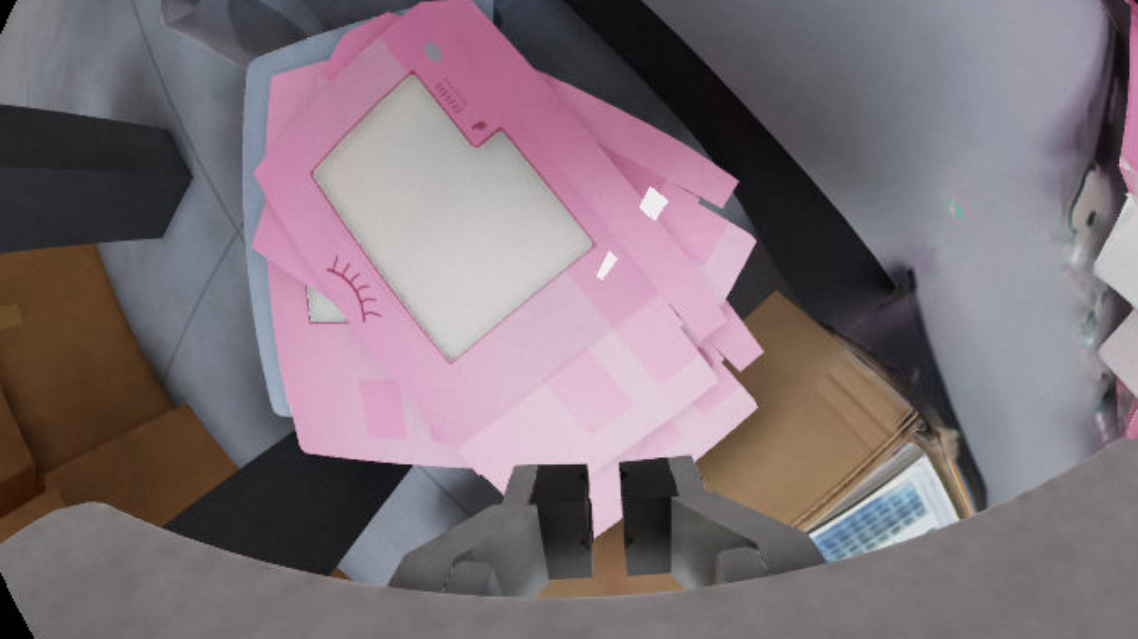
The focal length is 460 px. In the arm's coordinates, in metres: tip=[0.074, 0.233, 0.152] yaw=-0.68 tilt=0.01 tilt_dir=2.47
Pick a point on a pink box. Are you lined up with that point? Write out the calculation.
Pink box: pixel (726, 248)
Going straight down, the gripper lands at: (602, 326)
Offset right in the image: about 0.075 m
Offset up in the image: about 0.040 m
Image right, in the arm's axes = (cos(yaw), sin(yaw)) = (cos(-0.68), sin(-0.68)) = (0.778, -0.629)
Image up, in the arm's axes = (-sin(yaw), cos(yaw)) = (0.629, 0.778)
Move = offset right * image right + offset up * image up = 0.075 * (0.778, -0.629) + 0.040 * (0.629, 0.778) = (0.084, -0.016) m
New position = tip + move = (0.074, 0.233) + (0.084, -0.016) = (0.158, 0.217) m
Length of the move = sqrt(0.084^2 + (-0.016)^2) = 0.086 m
Lined up (within 0.02 m)? 0.086 >= 0.02, so no
